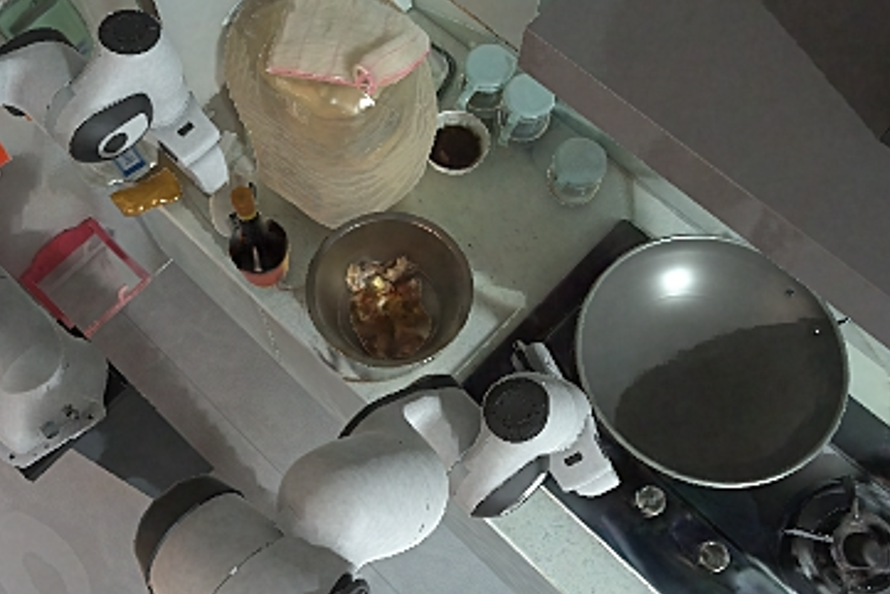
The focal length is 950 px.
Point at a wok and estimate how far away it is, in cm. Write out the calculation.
Position in the image: (772, 373)
Edge pixels: (599, 278), (822, 448)
Apparent span = √((822 − 599)² + (448 − 278)²) = 280 px
Real span ≈ 35.4 cm
Depth = focal length × real span ÷ apparent span = 950 × 35.4 ÷ 280 = 120.1 cm
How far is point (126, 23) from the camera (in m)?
1.060
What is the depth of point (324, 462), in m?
0.773
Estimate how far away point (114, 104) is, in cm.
106.6
